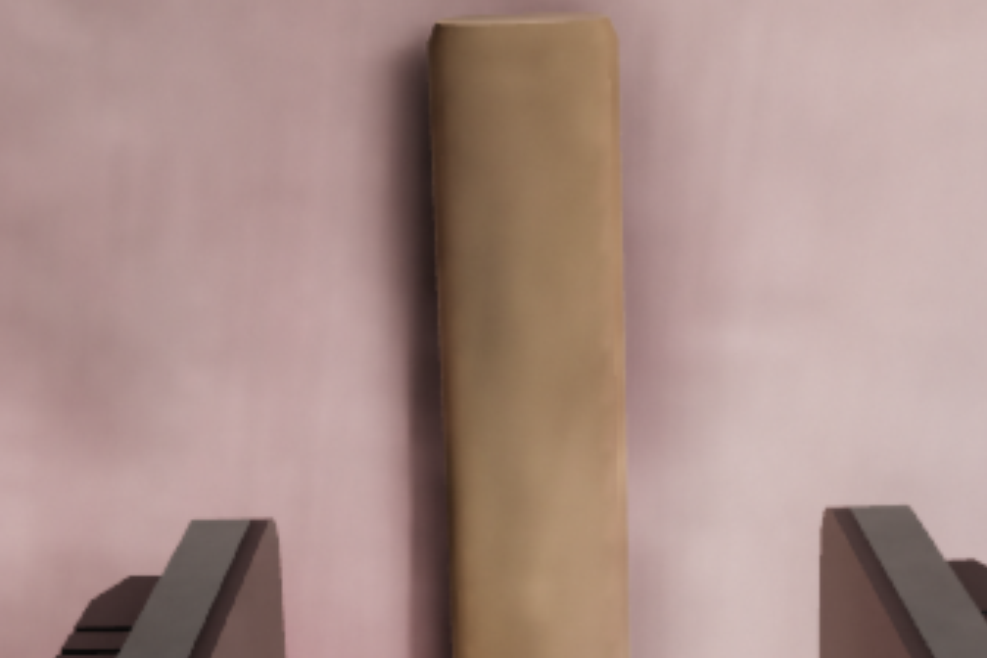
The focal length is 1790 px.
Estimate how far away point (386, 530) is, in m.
0.185
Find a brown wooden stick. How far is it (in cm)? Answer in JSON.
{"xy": [559, 277], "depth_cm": 16.5}
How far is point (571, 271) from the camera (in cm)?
16.5
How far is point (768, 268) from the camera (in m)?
0.179
